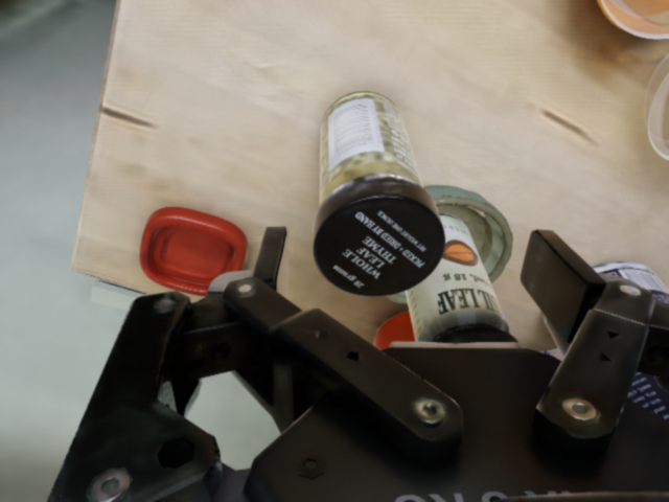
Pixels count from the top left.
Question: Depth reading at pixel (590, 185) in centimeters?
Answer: Approximately 28.3 cm.

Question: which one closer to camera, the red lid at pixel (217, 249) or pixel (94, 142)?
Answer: Pixel (94, 142).

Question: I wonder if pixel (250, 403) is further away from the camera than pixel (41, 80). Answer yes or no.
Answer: No.

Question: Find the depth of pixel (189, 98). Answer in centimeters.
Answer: Approximately 24.1 cm.

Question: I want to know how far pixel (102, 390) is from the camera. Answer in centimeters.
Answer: Approximately 8.4 cm.

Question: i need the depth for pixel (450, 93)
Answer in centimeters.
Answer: Approximately 24.3 cm.

